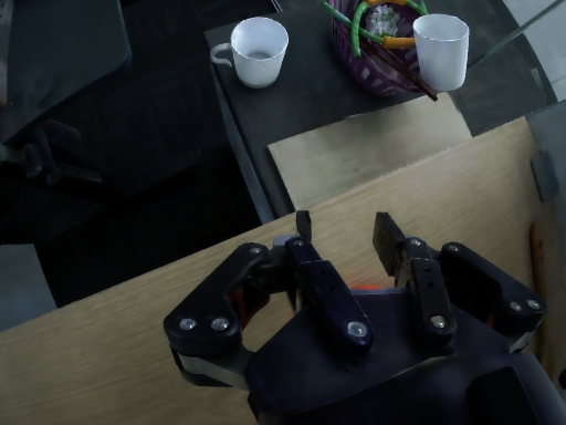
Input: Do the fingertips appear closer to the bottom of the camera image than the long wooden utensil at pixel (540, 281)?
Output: no
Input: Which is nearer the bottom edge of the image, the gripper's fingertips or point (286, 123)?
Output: the gripper's fingertips
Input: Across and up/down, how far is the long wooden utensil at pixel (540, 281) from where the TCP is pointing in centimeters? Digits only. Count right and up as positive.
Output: (27.6, -9.8)
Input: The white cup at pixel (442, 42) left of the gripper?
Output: no
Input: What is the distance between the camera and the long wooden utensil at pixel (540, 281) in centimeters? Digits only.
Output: 24.3
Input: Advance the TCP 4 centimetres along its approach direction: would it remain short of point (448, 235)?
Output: yes
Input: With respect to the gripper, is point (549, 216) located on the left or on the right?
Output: right
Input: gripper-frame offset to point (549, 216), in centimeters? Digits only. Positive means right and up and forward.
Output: (30.9, -3.2, 9.1)
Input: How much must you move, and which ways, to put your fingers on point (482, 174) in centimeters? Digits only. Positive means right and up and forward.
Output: (16.8, 1.4, 9.1)
